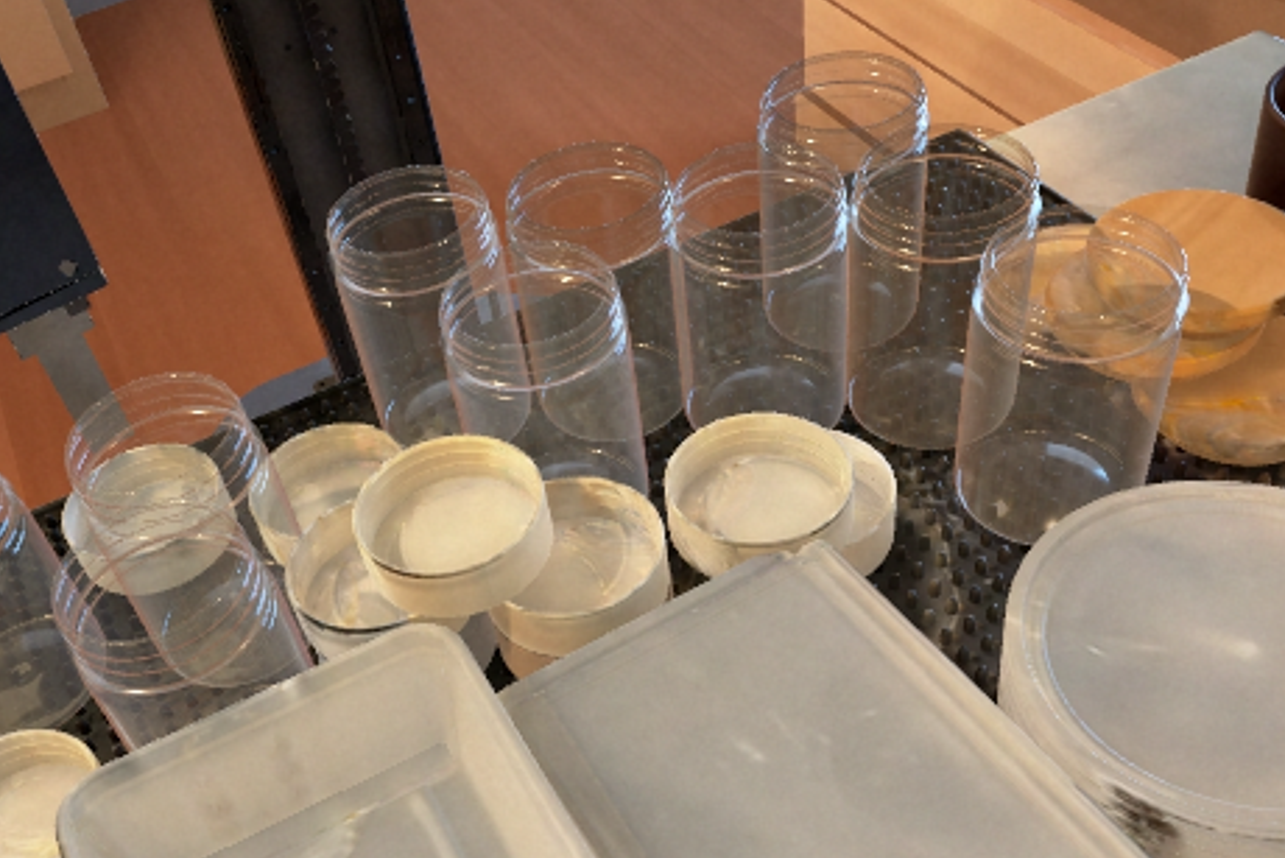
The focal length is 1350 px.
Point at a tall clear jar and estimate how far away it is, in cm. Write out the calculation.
Location: (772, 294)
Endpoints: (673, 285), (849, 285)
Span in pixels = 849 - 673 = 176 px
Real span ~ 6.0 cm
Distance from the camera = focal length * real span / span in pixels = 1350 * 6.0 / 176 = 46.0 cm
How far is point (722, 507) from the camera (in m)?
0.458
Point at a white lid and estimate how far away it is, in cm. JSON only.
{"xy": [453, 515], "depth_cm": 44.5}
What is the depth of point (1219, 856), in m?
0.340
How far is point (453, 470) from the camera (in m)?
0.454
